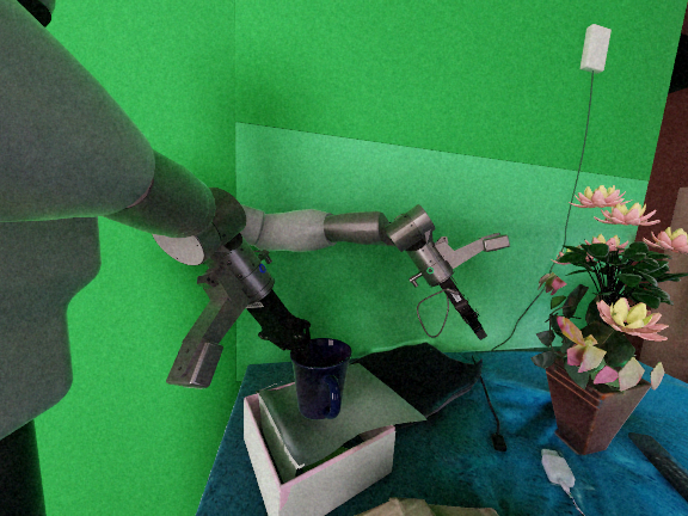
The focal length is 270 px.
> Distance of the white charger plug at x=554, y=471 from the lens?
0.41 meters
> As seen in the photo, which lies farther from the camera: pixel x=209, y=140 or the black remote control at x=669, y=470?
Pixel x=209, y=140
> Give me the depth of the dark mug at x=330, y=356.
0.50 meters
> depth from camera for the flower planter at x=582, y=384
0.43 meters
